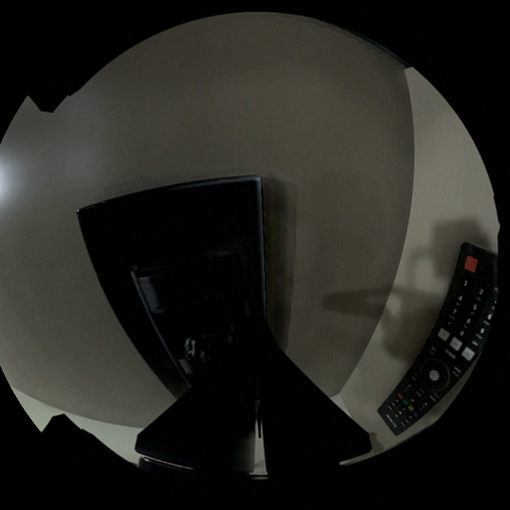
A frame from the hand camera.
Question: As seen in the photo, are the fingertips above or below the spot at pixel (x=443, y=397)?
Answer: above

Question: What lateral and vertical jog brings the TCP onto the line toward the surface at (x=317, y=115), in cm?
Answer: right: 3.5 cm / up: 11.0 cm

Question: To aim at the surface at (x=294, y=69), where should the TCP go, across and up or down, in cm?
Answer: right: 2.2 cm / up: 13.9 cm

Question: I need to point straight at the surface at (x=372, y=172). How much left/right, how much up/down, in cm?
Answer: right: 8.0 cm / up: 8.0 cm

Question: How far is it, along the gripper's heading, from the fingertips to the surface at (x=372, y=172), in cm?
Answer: 4.6 cm

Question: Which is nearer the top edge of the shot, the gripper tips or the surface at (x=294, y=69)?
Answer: the surface at (x=294, y=69)

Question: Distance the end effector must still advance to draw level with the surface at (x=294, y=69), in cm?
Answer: 3.4 cm

